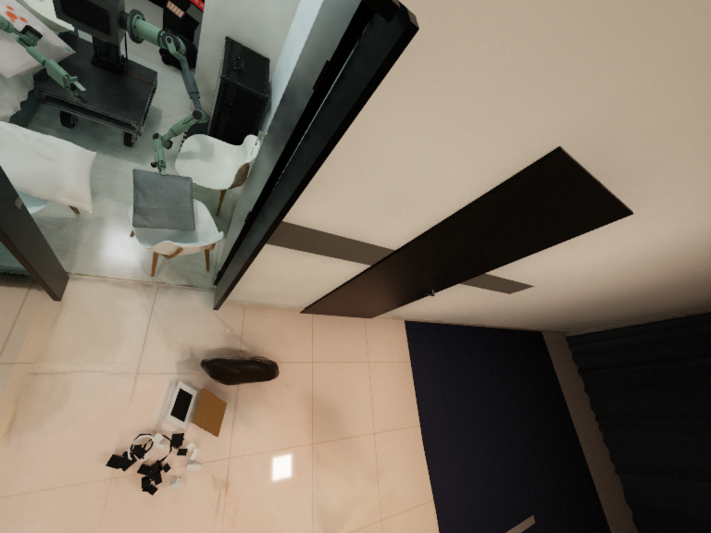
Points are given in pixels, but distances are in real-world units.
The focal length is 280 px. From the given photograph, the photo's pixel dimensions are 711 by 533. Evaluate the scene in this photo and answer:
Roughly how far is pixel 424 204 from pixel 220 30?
2.212 metres

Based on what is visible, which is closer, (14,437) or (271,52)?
(14,437)

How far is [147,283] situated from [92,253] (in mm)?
367

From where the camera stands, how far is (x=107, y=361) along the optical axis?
5.551 ft

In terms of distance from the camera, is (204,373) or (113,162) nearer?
(204,373)

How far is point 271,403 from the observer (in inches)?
82.84

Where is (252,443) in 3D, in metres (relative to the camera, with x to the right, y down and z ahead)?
(-0.719, 1.234, 1.941)

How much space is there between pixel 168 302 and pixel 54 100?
148.5 cm

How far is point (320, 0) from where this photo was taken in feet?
5.056

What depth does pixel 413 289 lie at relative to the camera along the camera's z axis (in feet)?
7.007

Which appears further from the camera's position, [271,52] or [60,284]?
[271,52]

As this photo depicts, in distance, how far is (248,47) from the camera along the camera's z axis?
7.286 feet

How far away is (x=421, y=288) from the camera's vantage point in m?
2.131

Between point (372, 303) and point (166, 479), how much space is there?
1.745 meters

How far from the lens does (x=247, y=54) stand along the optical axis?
2177mm

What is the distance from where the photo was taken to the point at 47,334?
159.5cm

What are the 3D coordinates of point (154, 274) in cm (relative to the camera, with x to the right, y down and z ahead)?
(-140.8, 5.5, 194.9)
